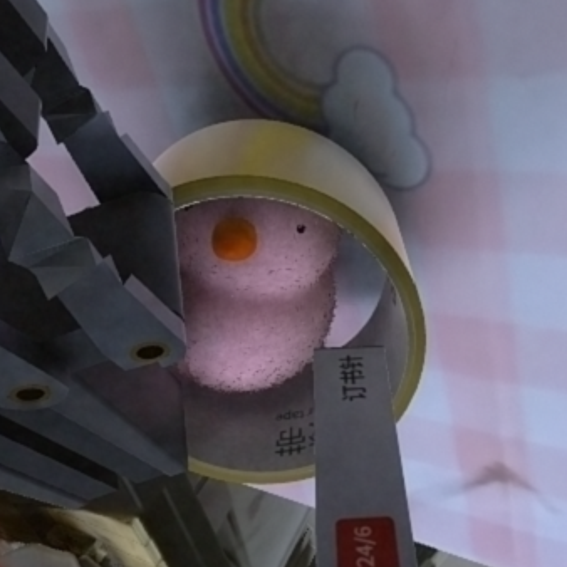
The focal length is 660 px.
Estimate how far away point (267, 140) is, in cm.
16.4
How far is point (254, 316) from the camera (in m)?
0.171
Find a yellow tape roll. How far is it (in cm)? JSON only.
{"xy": [312, 176], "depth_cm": 14.9}
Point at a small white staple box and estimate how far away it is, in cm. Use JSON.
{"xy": [369, 514], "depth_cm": 10.9}
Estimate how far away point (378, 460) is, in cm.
11.8
